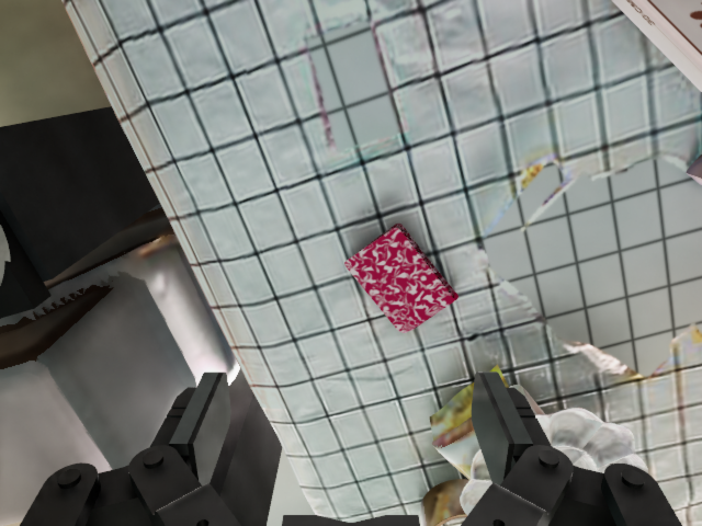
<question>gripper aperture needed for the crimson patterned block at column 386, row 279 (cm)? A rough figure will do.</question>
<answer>6</answer>
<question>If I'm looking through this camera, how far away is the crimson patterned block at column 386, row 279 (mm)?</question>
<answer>431</answer>
